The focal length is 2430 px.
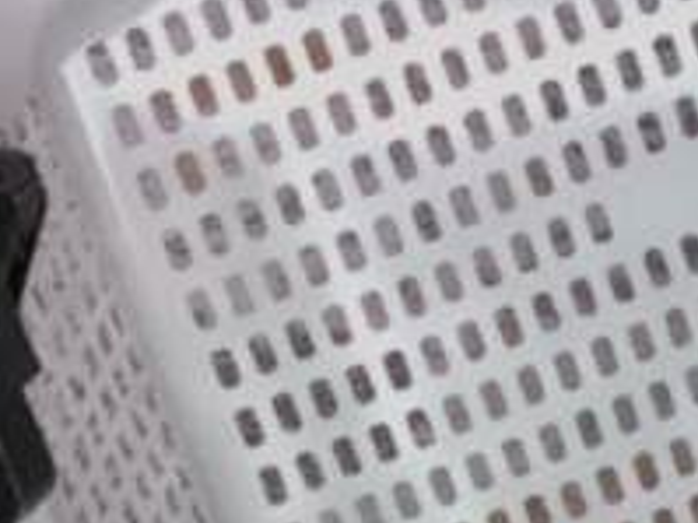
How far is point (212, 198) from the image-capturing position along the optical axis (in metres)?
0.57

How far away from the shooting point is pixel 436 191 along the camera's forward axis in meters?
0.57

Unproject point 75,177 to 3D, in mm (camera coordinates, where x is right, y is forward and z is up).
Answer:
(-63, 557, 19)

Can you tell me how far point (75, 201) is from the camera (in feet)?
1.81

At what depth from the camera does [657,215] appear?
1.906 ft

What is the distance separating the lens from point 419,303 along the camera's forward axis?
86.1 cm

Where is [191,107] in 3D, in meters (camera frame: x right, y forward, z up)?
(-0.037, 0.562, 0.036)

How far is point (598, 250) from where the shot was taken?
58.1 cm

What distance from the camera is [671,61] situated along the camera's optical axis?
2.925ft

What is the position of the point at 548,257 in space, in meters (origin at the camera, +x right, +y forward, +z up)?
(0.047, 0.580, 0.001)

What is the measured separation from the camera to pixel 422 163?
1.874ft

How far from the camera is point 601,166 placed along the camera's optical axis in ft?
1.89
